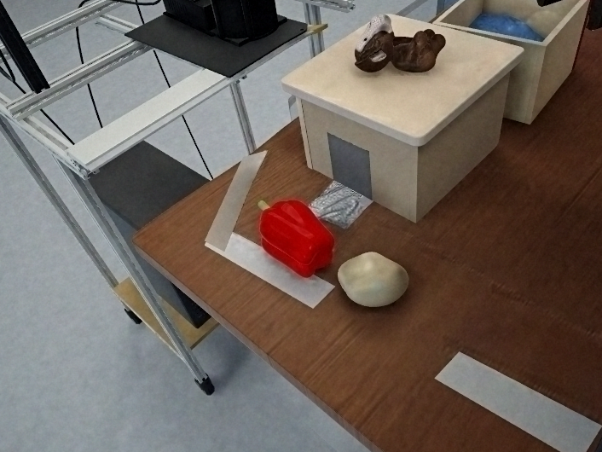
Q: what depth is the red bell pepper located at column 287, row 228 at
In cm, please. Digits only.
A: 39.1
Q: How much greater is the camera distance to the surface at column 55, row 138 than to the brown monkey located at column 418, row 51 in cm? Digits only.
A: 22.0
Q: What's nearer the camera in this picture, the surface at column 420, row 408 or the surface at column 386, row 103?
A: surface at column 420, row 408
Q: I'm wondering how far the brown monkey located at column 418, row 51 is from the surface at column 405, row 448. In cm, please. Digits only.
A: 29.3
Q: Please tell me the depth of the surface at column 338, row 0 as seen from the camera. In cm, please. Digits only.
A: 77.9
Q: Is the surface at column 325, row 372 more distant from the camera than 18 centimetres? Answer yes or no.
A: Yes
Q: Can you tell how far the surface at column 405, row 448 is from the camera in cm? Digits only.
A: 30.7
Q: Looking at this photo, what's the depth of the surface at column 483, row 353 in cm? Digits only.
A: 34.1
